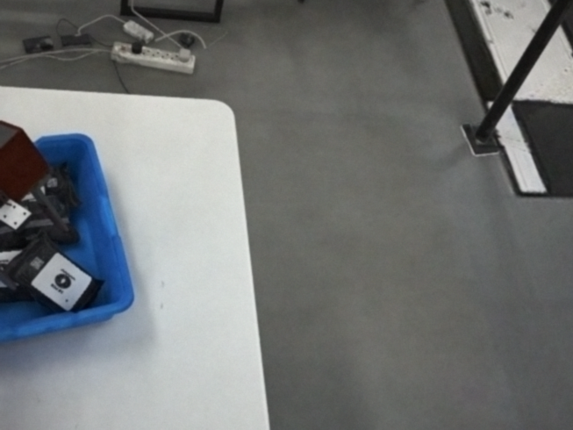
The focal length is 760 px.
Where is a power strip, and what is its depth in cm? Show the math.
Location: (186, 60)
Edge pixels: (112, 48), (193, 62)
Apparent span = √((193 - 112)² + (62 - 48)²) = 82 px
Real span ≈ 25.8 cm
Depth = focal length × real span / apparent span = 760 × 25.8 / 82 = 239.1 cm
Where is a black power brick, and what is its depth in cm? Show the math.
Location: (75, 41)
Edge pixels: (61, 42), (90, 40)
Apparent span = √((90 - 61)² + (42 - 40)²) = 29 px
Real span ≈ 8.9 cm
Depth = focal length × real span / apparent span = 760 × 8.9 / 29 = 233.2 cm
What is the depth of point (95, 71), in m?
2.398
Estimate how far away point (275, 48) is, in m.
2.683
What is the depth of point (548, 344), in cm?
222.4
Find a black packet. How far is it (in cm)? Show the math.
Location: (38, 275)
Edge pixels: (21, 251), (90, 305)
Apparent span = √((90 - 21)² + (305 - 251)²) = 88 px
Real span ≈ 12.2 cm
Depth = focal length × real span / apparent span = 760 × 12.2 / 88 = 105.4 cm
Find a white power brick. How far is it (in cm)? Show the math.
Location: (141, 32)
Edge pixels: (124, 23), (150, 39)
Apparent span = √((150 - 124)² + (39 - 23)²) = 31 px
Real span ≈ 10.1 cm
Depth = focal length × real span / apparent span = 760 × 10.1 / 31 = 247.6 cm
